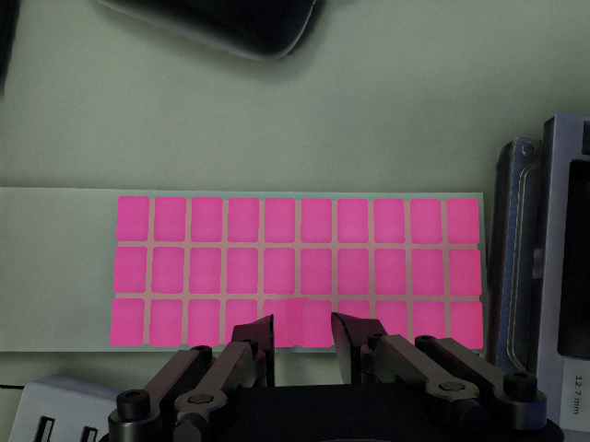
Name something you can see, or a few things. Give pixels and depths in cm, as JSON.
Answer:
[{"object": "pink label", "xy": [291, 314], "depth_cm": 23.7}, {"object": "hard disk drive", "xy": [524, 173], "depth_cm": 23.2}]

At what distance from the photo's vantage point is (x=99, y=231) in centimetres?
24.0

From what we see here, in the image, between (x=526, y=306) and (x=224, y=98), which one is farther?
(x=224, y=98)

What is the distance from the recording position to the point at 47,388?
0.21 m

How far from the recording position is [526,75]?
25.9 cm

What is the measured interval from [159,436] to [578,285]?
175 mm

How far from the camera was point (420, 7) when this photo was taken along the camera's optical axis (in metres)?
0.26

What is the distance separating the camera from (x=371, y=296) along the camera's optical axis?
238mm

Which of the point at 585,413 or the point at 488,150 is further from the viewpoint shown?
the point at 488,150

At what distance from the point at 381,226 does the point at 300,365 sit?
6.6cm

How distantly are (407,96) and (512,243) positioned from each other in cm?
7.8

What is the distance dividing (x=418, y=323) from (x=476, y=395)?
0.12m

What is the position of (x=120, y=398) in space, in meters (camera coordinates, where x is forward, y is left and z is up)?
(0.113, 0.034, -0.034)

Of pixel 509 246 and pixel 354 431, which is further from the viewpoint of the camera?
pixel 509 246

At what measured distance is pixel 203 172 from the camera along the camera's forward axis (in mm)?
248

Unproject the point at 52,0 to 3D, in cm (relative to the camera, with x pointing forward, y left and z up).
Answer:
(25.7, 10.6, 9.7)

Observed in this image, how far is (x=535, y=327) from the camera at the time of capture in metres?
0.22

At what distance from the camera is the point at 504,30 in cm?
26.2
